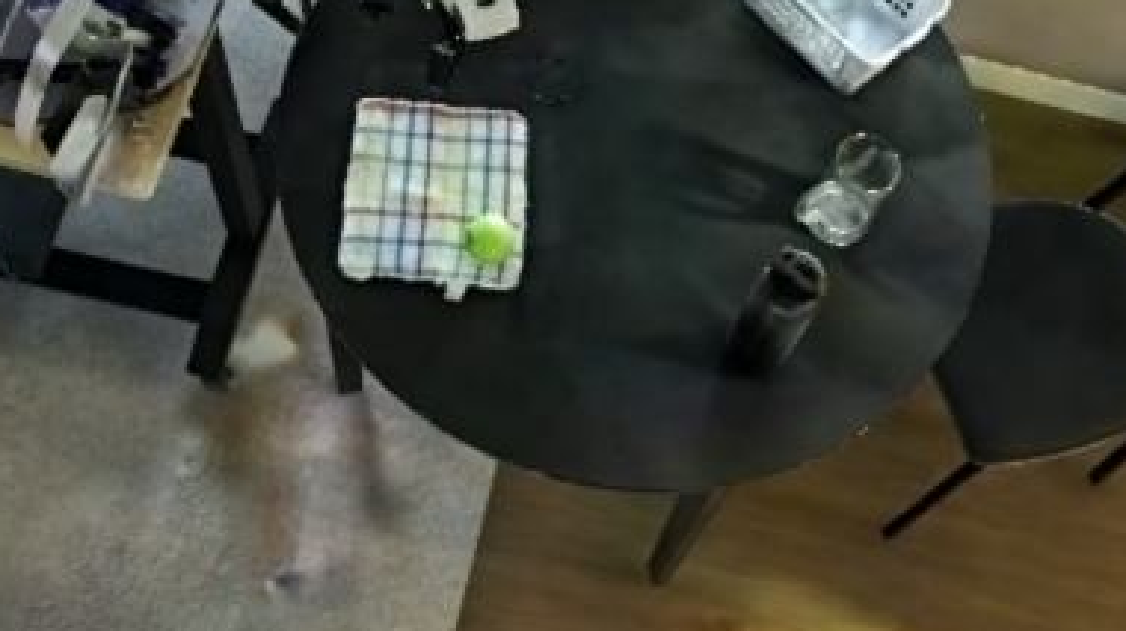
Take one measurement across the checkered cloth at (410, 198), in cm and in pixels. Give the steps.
Physical span ≈ 25.7 cm
Opposite edges: (343, 192), (524, 209)
Span in pixels = sqrt((524 - 343)^2 + (209 - 192)^2) = 182 px
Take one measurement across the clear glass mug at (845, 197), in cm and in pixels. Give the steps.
Physical span ≈ 17.0 cm
Opposite edges: (817, 236), (886, 142)
Span in pixels = sqrt((886 - 817)^2 + (236 - 142)^2) = 117 px
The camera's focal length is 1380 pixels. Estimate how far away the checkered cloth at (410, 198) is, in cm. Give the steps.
Depth = focal length * physical span / span in pixels = 1380 * 25.7 / 182 = 194.9 cm
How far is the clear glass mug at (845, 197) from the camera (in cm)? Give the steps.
Depth = focal length * physical span / span in pixels = 1380 * 17.0 / 117 = 200.5 cm
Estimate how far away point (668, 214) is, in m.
1.999
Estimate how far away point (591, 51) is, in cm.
207.7
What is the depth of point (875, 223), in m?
2.031
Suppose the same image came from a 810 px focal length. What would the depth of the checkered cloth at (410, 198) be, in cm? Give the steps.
Depth = focal length * physical span / span in pixels = 810 * 25.7 / 182 = 114.4 cm
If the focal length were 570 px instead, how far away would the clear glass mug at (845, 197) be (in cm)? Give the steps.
Depth = focal length * physical span / span in pixels = 570 * 17.0 / 117 = 82.8 cm
